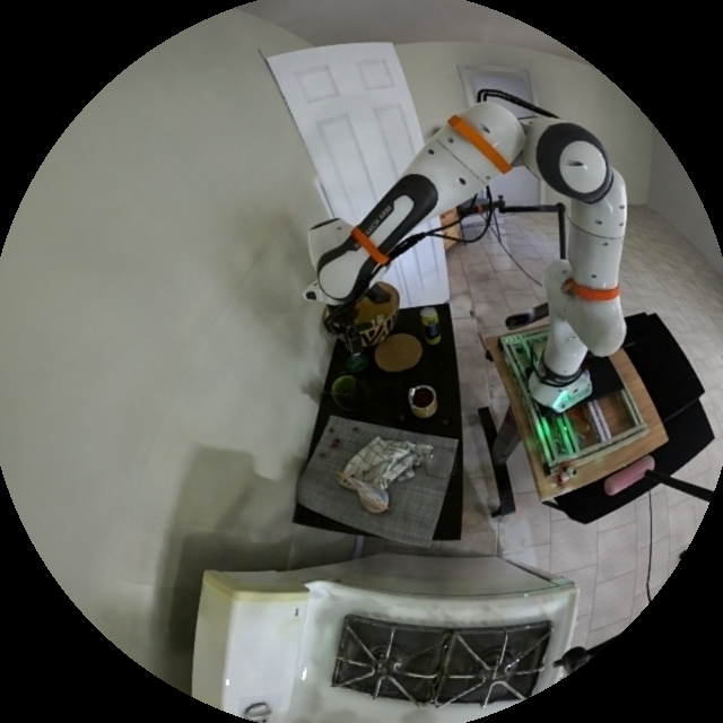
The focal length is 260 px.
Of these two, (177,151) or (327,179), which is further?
(327,179)

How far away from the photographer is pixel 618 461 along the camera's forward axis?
46.3cm

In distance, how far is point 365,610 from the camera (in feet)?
1.203

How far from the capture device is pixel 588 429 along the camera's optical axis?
1.822 feet

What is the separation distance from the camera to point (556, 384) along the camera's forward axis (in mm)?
553

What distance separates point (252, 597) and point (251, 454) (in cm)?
38.3

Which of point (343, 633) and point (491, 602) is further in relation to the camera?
point (343, 633)

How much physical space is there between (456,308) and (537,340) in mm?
1285

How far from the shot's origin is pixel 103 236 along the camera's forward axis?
9.62 inches

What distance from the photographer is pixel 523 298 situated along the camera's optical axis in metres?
1.864

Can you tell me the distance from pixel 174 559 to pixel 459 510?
2.262ft

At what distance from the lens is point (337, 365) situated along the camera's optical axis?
104.1 centimetres

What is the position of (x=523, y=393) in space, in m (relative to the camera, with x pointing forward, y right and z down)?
(0.692, 0.503, 0.100)

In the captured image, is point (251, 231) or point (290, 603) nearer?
point (290, 603)

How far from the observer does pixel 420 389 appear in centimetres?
80.5

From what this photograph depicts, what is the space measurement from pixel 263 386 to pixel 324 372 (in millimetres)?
363

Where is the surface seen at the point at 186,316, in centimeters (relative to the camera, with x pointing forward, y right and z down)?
(44.3, -35.8, -9.2)
